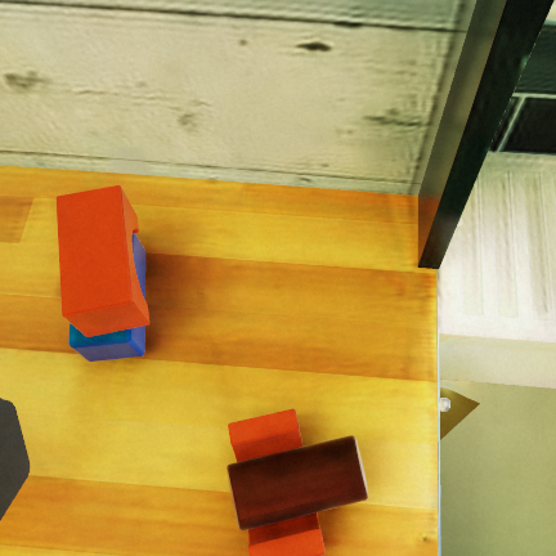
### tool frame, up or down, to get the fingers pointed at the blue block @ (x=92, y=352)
down

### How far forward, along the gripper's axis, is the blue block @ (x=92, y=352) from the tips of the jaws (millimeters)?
about 178 mm

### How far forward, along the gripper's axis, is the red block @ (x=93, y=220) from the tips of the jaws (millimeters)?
about 187 mm

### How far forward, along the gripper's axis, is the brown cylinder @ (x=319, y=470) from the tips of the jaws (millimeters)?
about 123 mm

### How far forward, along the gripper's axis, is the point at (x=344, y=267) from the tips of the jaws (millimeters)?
about 230 mm

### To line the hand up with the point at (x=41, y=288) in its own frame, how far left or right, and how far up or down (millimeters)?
146 mm left, 84 mm down

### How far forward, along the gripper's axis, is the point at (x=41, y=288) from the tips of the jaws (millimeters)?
about 220 mm

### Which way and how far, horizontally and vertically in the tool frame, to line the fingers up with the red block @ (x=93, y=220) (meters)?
0.099 m left, 0.034 m down

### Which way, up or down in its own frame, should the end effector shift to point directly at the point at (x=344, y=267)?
down

